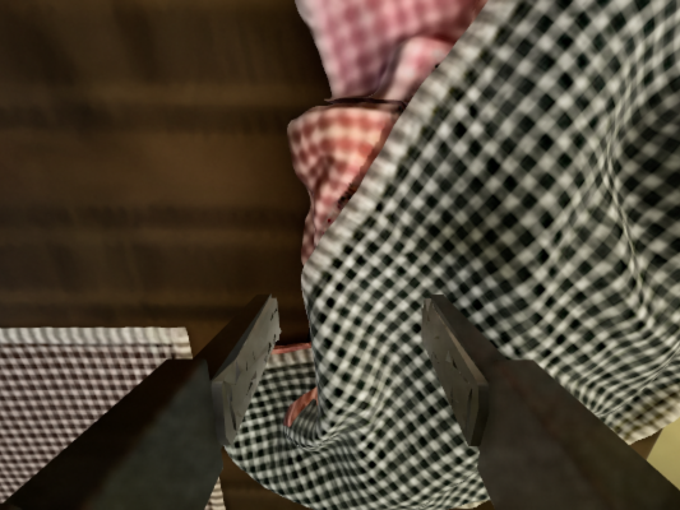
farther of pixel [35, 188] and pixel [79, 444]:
pixel [35, 188]
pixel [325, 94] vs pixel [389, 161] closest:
pixel [389, 161]
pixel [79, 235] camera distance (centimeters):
18
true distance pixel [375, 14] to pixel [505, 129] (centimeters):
7
